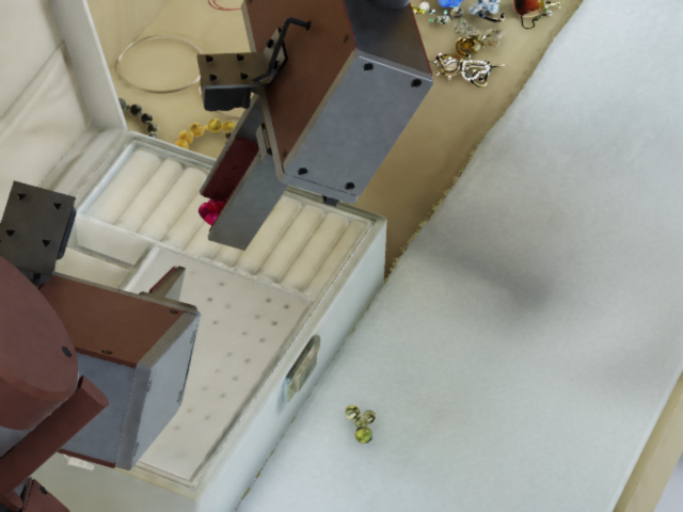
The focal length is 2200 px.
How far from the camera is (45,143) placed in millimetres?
1271

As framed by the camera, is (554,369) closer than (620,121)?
Yes

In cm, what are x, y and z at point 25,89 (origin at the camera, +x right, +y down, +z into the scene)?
(-18.0, -9.5, 125.1)

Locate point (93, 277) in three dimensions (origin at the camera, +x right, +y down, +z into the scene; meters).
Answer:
(-0.140, 0.012, 1.245)

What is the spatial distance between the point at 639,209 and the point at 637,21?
18.2 cm

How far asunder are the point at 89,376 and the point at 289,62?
315 mm

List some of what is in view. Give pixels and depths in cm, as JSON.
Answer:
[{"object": "black beaded bracelet", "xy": [155, 128], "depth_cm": 138.9}, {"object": "translucent bead earring", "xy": [493, 37], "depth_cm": 146.0}, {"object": "rhinestone heart earring", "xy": [489, 67], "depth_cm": 143.9}, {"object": "blue crystal earring", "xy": [479, 10], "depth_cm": 147.8}, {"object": "yellow beaded bracelet", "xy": [218, 125], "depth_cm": 139.2}, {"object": "yellow-green bead earring", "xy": [350, 414], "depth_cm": 120.8}]

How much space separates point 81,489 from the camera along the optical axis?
45.33 inches

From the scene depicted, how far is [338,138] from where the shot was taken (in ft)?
3.52

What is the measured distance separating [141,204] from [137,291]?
0.234ft

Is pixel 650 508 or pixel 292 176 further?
pixel 650 508

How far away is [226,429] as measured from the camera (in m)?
1.15

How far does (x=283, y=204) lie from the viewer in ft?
4.17

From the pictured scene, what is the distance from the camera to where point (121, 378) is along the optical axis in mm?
839

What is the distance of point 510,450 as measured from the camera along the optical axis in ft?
3.94

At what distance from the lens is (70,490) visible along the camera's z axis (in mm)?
1157

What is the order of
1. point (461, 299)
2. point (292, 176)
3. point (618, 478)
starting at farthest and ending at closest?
point (461, 299), point (618, 478), point (292, 176)

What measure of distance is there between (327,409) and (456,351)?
8.6 cm
